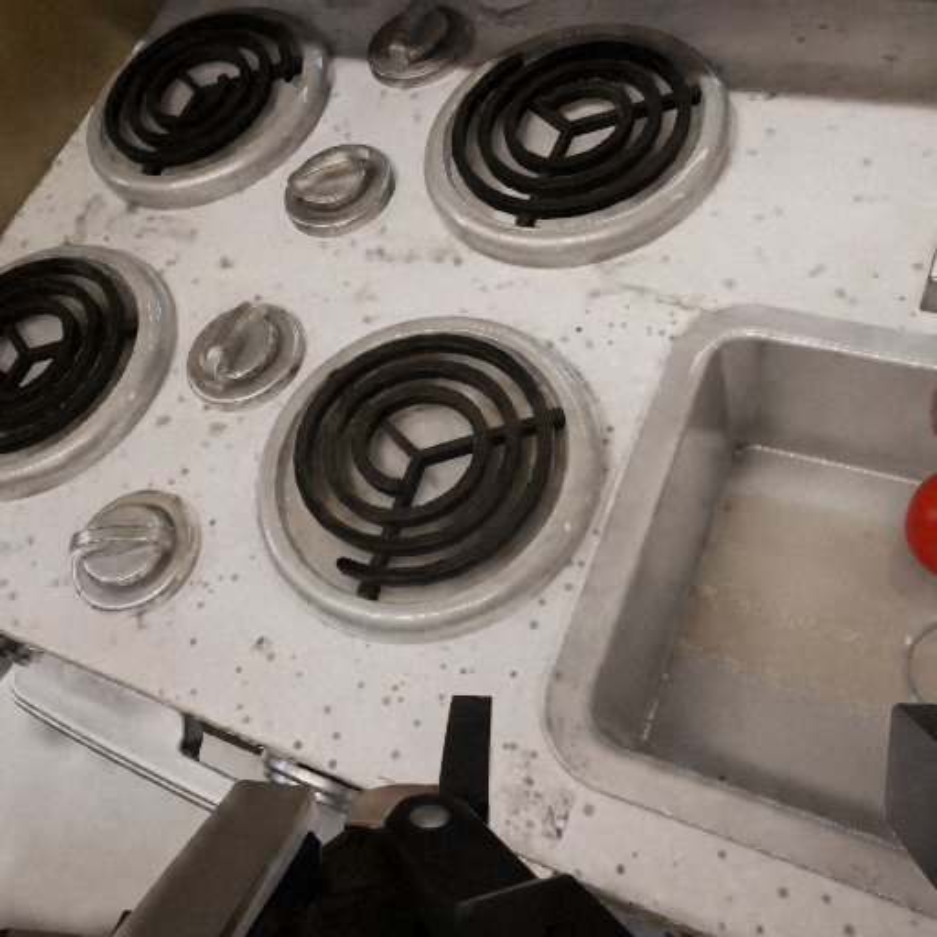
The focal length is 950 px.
jaw alignment to the stove knob at (420, 30): 73 mm to the left / 201 mm up
gap fingertips pixel (103, 268): 380 mm
pixel (312, 564) horizontal side vs hand: left
offset from gripper axis to pixel (215, 165): 171 mm to the left / 134 mm up
